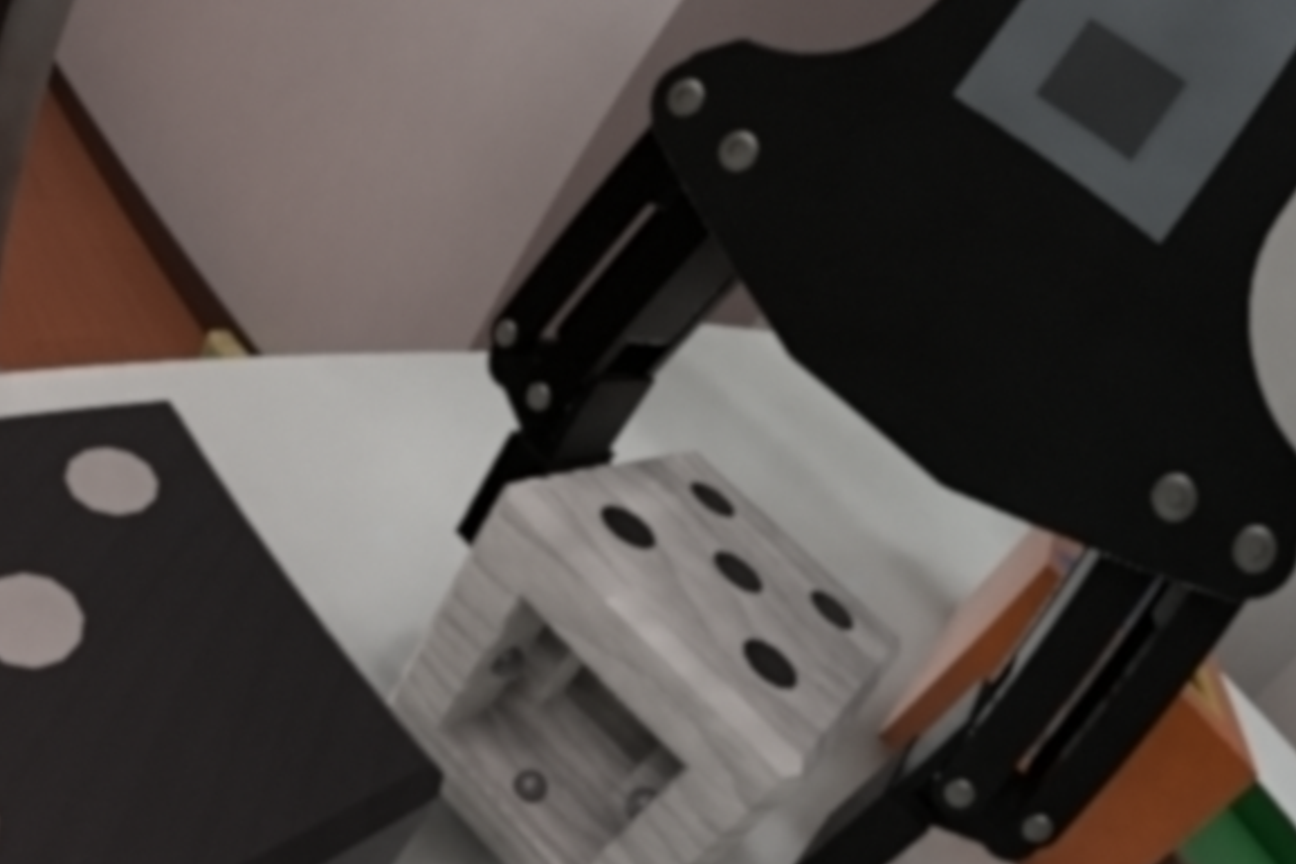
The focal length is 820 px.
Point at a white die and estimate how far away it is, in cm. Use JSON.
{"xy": [603, 717], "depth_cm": 11.7}
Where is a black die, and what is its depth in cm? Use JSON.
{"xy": [68, 748], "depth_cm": 3.8}
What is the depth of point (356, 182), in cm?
115.6
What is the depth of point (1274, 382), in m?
0.604
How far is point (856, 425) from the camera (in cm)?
43.6
